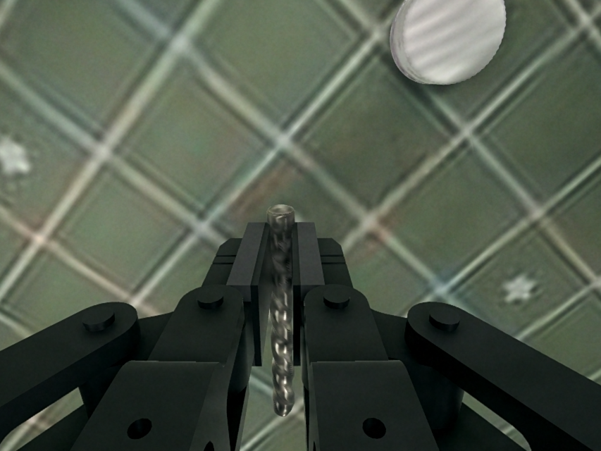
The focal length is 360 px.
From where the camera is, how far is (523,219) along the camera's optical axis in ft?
0.497

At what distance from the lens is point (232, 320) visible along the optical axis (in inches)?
2.49

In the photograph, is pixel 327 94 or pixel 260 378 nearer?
pixel 327 94

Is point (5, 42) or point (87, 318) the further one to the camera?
point (5, 42)

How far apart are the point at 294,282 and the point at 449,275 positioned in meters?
0.108

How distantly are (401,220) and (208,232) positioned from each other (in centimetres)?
8.0

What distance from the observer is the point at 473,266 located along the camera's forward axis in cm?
15.9

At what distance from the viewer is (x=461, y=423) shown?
0.067 metres

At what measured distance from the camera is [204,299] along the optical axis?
0.066m

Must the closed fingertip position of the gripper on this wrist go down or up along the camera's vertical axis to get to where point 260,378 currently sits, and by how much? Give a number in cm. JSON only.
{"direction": "down", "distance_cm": 6.6}

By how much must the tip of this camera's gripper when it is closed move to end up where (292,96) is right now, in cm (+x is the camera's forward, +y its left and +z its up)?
(2.4, -0.3, 5.7)

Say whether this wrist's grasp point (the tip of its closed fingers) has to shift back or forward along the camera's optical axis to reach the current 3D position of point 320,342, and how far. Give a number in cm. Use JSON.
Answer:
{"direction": "back", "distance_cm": 4.9}

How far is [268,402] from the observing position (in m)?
0.188

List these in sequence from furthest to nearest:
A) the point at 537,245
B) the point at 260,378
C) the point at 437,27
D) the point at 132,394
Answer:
1. the point at 260,378
2. the point at 537,245
3. the point at 437,27
4. the point at 132,394

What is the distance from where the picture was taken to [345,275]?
0.087m

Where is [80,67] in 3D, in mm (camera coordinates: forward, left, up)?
(126, 77, 55)

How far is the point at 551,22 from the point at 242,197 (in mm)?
124

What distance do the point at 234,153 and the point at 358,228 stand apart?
0.058m

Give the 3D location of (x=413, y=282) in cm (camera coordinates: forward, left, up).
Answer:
(16.2, -5.0, -2.5)

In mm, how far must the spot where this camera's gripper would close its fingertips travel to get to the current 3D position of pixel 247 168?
50

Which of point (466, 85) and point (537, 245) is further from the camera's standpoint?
point (537, 245)

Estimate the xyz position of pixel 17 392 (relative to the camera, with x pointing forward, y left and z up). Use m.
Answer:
(0.049, 0.038, -0.023)

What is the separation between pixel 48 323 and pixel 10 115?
0.304ft

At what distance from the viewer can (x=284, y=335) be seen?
11.8cm

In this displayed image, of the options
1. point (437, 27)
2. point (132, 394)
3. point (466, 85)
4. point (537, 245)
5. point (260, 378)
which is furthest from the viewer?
point (260, 378)

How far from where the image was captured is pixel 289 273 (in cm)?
11.0

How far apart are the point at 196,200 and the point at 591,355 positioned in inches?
7.88
